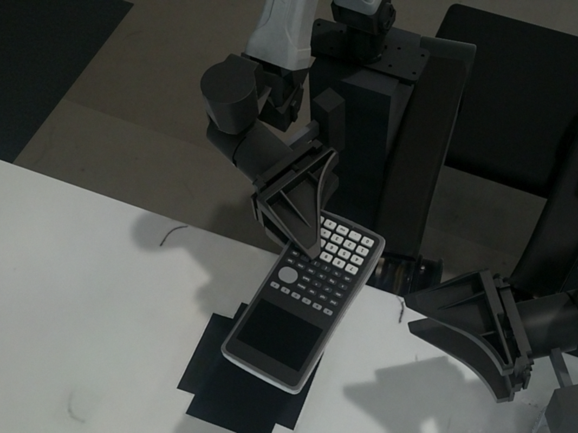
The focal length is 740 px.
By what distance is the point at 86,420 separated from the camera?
2.829 ft

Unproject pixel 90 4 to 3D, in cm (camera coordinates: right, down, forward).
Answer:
(-60.6, -64.9, 229.0)

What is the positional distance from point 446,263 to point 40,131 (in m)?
1.147

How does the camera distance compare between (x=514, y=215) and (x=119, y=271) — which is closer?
(x=119, y=271)

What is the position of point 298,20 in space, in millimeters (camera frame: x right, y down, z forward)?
(11, -216, 823)

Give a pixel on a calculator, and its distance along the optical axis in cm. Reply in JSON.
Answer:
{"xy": [320, 290], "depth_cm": 73.7}

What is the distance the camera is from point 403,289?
1168mm

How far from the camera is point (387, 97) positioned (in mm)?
1156

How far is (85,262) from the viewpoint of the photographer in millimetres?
969

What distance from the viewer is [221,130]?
79.9 centimetres

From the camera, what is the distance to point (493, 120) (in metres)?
1.434

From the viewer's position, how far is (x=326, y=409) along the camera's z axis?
0.854m

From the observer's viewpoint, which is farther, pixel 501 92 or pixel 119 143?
pixel 119 143

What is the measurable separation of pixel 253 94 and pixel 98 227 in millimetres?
342

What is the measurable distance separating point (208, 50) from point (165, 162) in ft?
1.331

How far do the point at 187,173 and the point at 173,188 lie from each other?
57 mm

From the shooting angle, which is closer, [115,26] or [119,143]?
[119,143]

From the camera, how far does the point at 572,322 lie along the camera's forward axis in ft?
2.304
